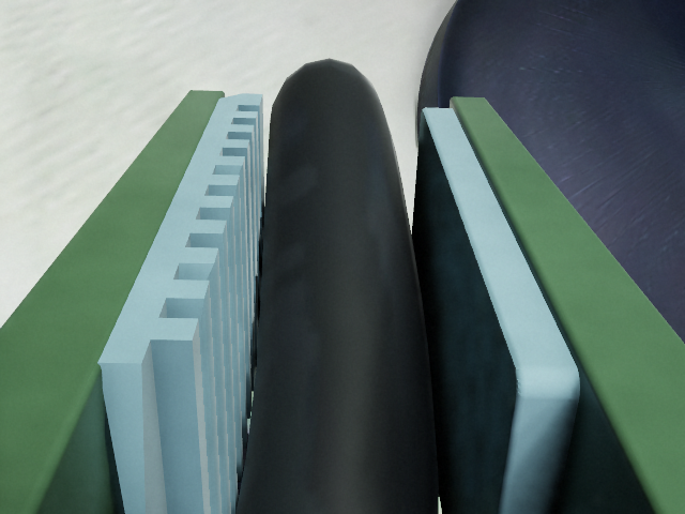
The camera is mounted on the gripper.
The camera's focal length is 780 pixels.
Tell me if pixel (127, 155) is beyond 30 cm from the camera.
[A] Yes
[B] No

[B]

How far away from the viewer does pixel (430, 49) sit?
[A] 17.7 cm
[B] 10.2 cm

[A]

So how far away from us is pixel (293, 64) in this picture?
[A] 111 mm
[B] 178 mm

[B]

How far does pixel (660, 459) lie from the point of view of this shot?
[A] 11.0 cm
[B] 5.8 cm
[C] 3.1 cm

[C]

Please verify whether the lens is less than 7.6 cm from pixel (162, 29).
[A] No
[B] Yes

[A]

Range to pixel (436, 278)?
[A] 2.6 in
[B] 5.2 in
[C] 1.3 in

[A]

